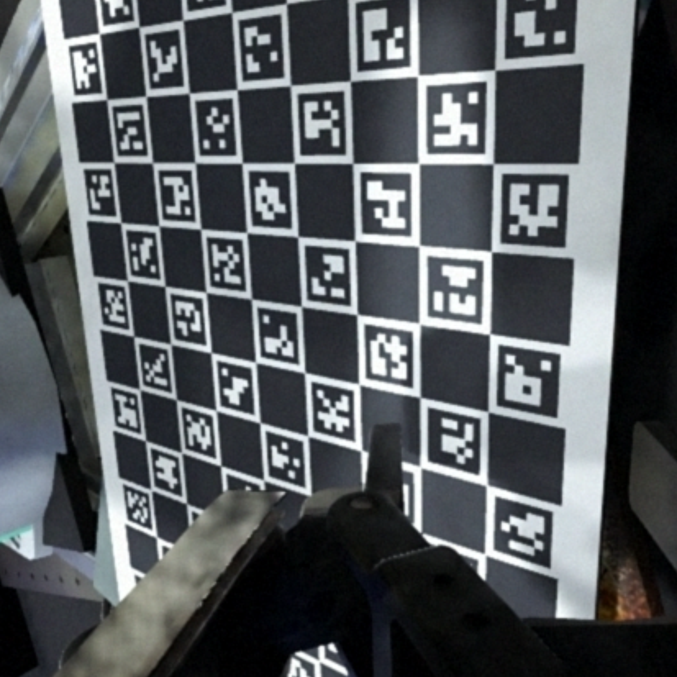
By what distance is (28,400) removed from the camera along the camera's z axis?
32.1 centimetres

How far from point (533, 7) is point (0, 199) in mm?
266

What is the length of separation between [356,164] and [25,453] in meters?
0.226

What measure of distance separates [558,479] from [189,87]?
0.495 feet

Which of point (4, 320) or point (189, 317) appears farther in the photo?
point (4, 320)

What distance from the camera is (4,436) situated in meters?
0.318

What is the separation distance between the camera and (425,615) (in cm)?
8.4

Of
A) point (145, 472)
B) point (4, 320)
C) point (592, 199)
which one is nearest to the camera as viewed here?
point (592, 199)

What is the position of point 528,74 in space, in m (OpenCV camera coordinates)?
(0.041, -0.056, 0.147)

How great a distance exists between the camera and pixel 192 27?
204 millimetres

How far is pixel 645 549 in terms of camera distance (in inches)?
7.96

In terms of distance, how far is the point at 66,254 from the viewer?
0.389 metres

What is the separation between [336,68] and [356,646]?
13.3 cm

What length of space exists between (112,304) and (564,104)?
0.580 ft

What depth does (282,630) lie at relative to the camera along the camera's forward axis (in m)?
0.115

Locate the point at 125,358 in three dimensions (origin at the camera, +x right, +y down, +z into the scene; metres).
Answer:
(-0.076, 0.007, 0.263)

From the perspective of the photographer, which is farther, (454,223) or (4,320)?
(4,320)

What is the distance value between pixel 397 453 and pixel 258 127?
0.104 meters

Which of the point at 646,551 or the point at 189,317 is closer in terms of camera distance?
the point at 646,551

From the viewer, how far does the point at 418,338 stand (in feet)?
0.591

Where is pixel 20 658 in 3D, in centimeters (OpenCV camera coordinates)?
(-25.2, 25.5, 59.0)

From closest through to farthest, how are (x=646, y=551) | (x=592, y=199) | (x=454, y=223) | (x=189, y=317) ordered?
(x=592, y=199), (x=454, y=223), (x=646, y=551), (x=189, y=317)

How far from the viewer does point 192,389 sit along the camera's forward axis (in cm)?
24.3
